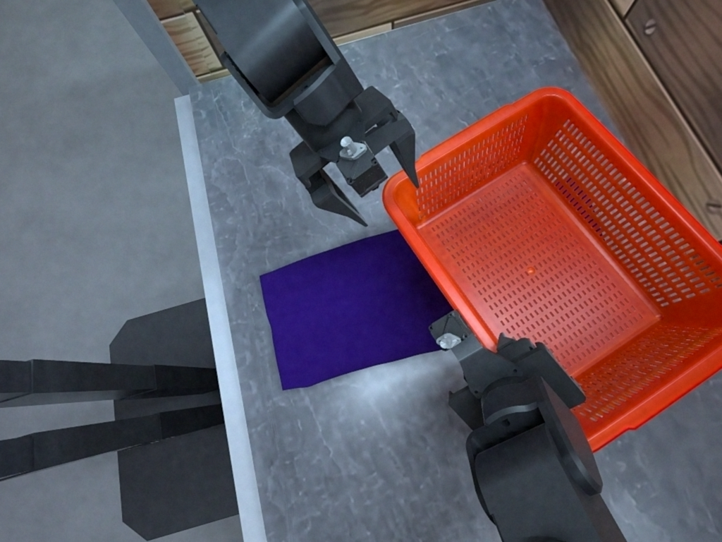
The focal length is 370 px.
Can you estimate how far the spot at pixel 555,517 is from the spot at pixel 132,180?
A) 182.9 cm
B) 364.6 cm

A

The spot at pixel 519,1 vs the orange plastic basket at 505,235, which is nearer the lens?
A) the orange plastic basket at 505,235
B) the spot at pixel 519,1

A

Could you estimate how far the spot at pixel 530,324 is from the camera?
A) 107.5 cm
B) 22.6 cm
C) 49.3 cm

C

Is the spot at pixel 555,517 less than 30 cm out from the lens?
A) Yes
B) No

A

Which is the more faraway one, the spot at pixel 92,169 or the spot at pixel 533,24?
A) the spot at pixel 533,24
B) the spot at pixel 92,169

B

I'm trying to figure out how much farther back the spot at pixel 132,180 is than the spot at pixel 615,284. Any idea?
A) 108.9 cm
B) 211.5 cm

A

